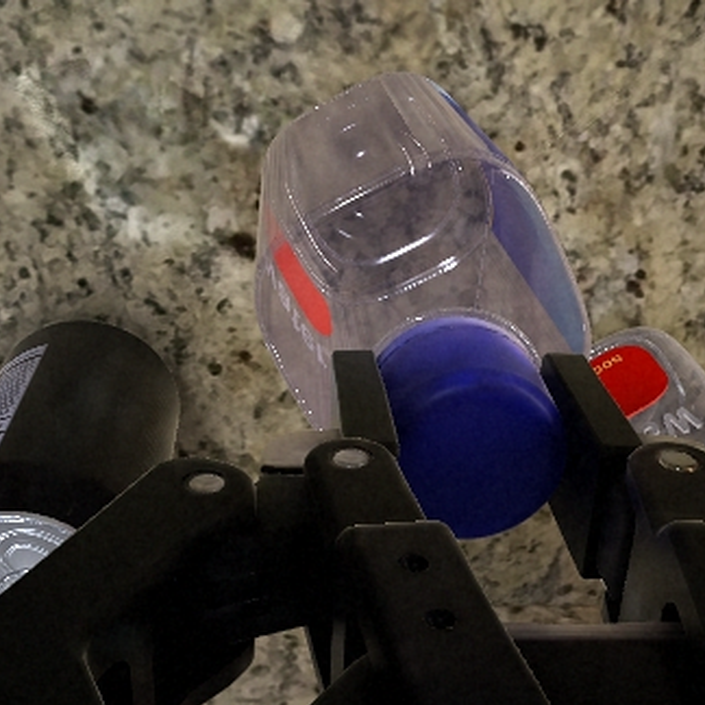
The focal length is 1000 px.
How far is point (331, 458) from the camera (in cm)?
12.6
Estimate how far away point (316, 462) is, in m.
0.125
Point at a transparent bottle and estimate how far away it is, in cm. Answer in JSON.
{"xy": [347, 194], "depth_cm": 19.3}
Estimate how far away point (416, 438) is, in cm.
14.9
